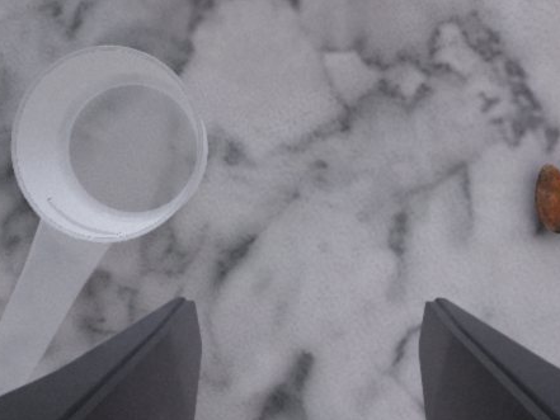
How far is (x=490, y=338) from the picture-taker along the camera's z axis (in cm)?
8.2

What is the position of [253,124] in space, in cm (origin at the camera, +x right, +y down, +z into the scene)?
(-0.8, -2.6, 24.3)

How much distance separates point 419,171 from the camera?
24.6cm

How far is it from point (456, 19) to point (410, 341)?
102 millimetres

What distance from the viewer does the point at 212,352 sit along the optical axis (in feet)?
0.806

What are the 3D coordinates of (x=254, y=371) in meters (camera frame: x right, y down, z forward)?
(-0.008, 0.050, 0.247)

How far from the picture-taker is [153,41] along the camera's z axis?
24.0cm

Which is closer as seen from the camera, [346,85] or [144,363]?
[144,363]

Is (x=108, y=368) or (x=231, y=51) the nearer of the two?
(x=108, y=368)

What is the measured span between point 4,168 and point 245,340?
8.9cm

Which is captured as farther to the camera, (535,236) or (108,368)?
(535,236)

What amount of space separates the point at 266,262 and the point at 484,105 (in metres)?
0.084

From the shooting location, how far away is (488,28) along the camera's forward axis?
24.5 cm

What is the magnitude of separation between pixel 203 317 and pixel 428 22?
114mm

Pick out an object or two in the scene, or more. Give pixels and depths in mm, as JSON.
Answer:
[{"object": "white scoop", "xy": [118, 150], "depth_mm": 240}]

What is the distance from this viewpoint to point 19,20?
237 millimetres

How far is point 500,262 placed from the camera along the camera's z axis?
24.9 centimetres

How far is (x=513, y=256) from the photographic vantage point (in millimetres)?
249
